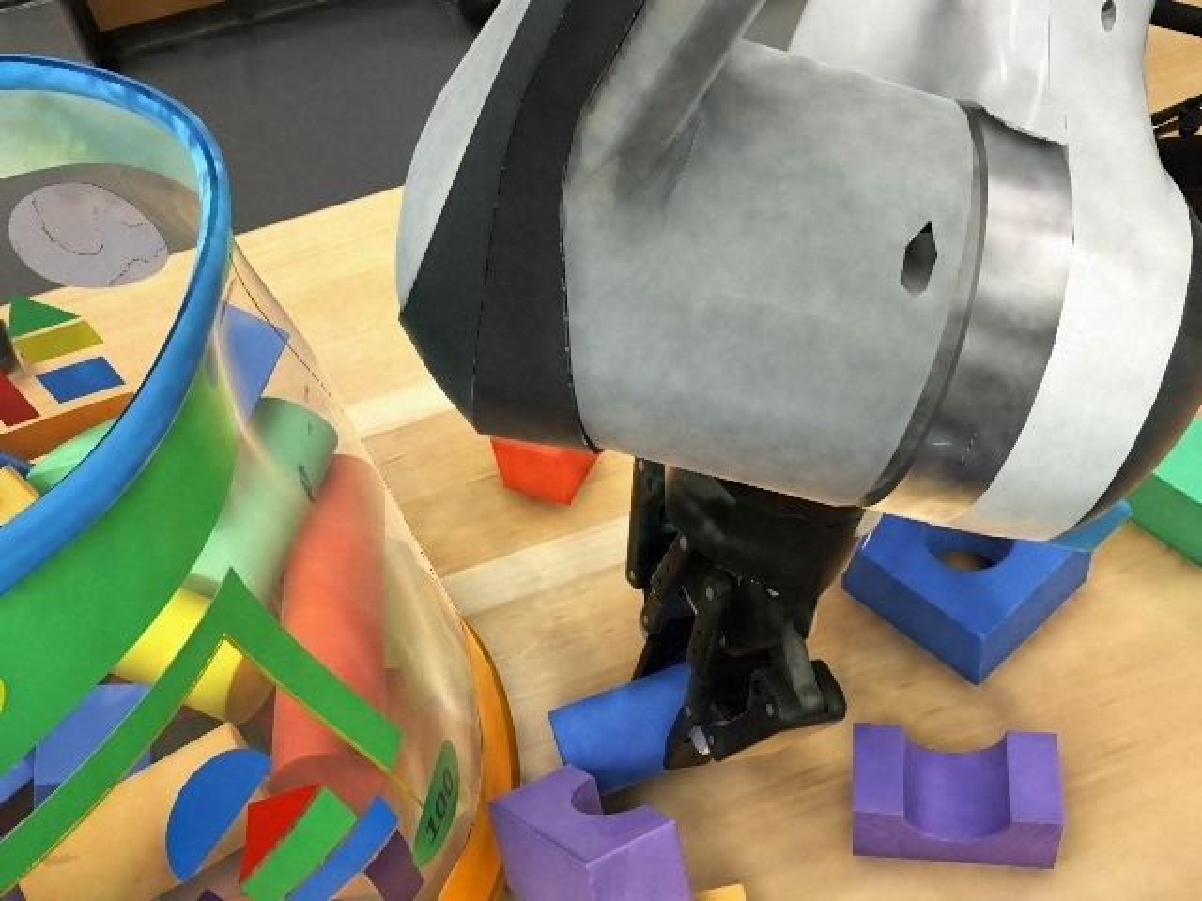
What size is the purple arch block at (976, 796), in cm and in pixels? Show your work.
Actual size ≈ 7.5 cm
Edges: (853, 790), (1062, 801)
Size in pixels = √((1062 − 853)² + (801 − 790)²) = 209 px
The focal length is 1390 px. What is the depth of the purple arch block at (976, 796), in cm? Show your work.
Depth = focal length × actual size / size in pixels = 1390 × 7.5 / 209 = 49.9 cm
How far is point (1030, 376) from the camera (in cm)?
28.2
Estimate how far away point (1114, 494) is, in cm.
30.1
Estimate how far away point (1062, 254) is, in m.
0.281
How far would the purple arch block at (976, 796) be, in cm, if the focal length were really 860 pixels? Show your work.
Depth = focal length × actual size / size in pixels = 860 × 7.5 / 209 = 30.9 cm
